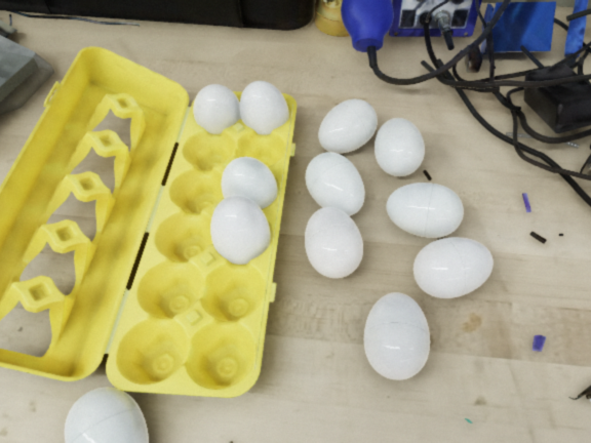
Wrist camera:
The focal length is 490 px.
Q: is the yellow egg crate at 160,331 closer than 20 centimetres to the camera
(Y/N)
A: N
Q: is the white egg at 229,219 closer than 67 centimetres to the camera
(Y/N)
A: Y
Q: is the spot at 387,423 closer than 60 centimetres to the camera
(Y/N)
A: Y
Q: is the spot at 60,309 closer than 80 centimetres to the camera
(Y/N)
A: Y
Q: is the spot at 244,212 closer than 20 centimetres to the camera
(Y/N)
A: N
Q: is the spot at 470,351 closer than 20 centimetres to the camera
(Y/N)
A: N
